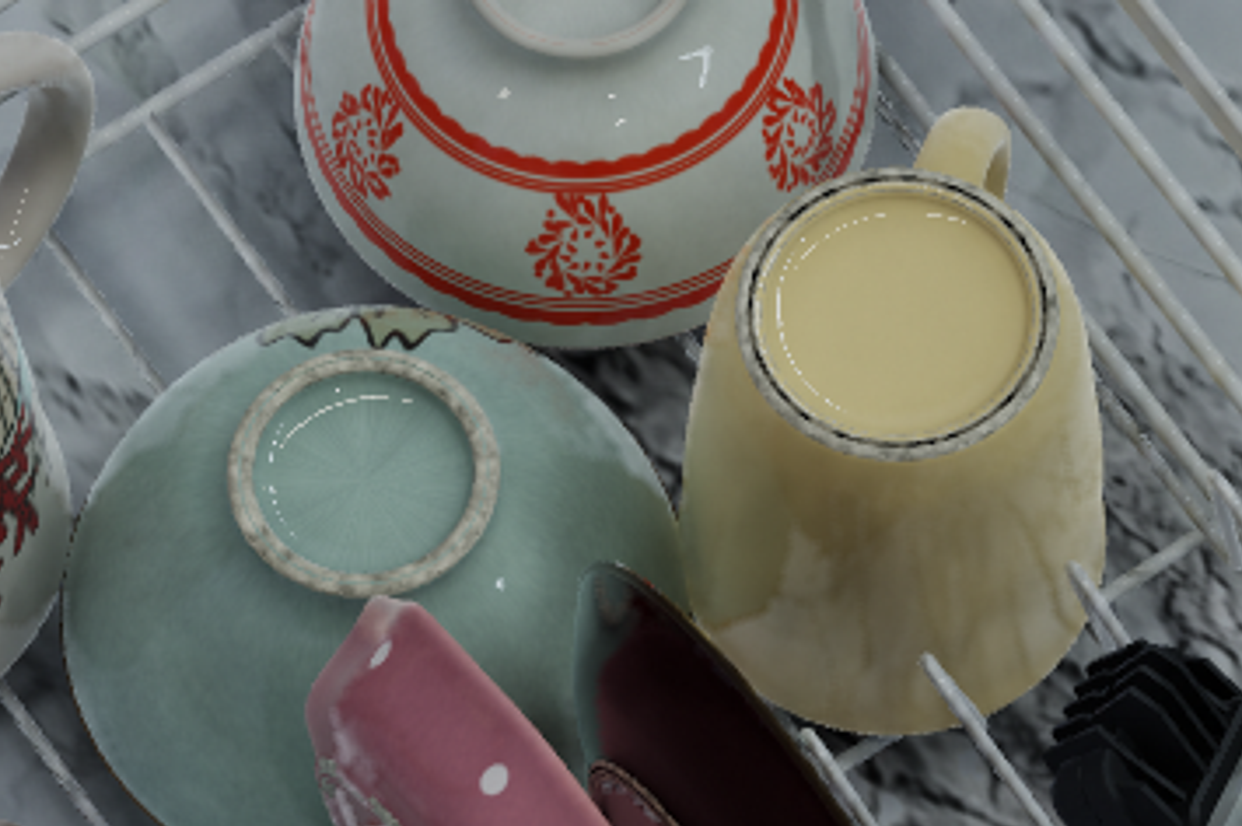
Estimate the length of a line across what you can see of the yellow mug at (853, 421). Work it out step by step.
True span ≈ 7.6 cm
Endpoints: (690, 421), (1097, 421)
Span in the image = 1097 - 690 = 407 px
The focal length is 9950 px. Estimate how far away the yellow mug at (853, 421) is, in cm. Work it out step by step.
Depth = focal length · true span / span in the image = 9950 · 7.6 / 407 = 185.8 cm
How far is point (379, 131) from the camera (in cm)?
192.4
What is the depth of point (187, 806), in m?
1.893
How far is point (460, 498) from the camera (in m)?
1.860
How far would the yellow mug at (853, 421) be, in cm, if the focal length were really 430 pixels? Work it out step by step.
Depth = focal length · true span / span in the image = 430 · 7.6 / 407 = 8.0 cm
